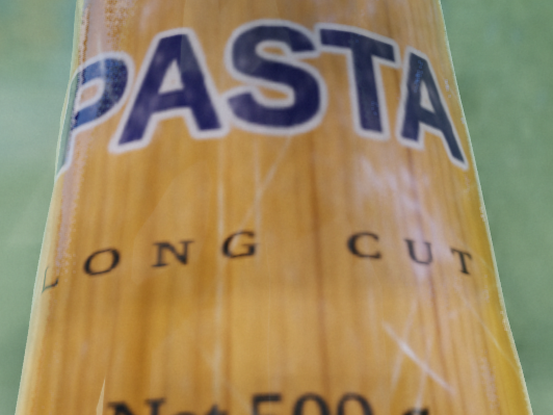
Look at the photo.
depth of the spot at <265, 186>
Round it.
Maybe 8 cm.
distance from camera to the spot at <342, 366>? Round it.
It's about 7 cm away.
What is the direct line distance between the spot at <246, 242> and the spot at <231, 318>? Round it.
Looks like 1 cm.
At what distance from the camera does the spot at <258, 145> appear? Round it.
About 9 cm.
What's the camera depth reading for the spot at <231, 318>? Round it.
Roughly 8 cm from the viewpoint.
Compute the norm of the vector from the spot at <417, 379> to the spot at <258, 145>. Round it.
Straight line: 3 cm.
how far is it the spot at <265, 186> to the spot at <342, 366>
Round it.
~2 cm
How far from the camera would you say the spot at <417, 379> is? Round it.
Around 7 cm.
